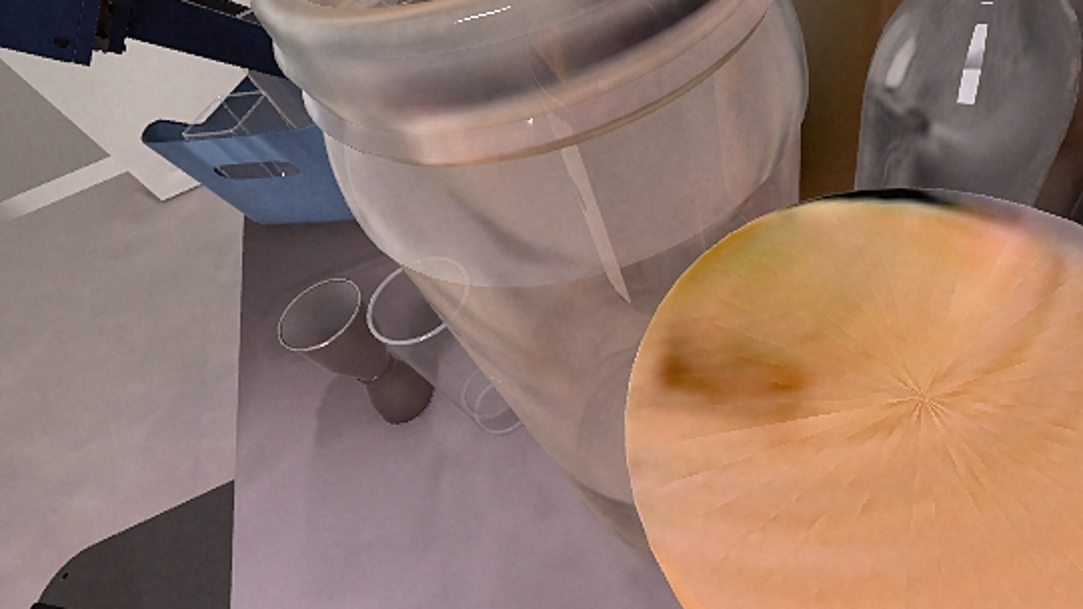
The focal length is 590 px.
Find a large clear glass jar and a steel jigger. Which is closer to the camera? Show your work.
Large clear glass jar: at (523, 53), depth ≈ 8.1 cm
Steel jigger: at (311, 325), depth ≈ 30.5 cm
Compare the depths: 8.1 < 30.5
Closer: large clear glass jar
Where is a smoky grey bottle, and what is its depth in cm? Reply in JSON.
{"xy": [965, 121], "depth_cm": 17.5}
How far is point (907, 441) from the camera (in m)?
0.080
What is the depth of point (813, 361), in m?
0.091
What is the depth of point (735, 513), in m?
0.079
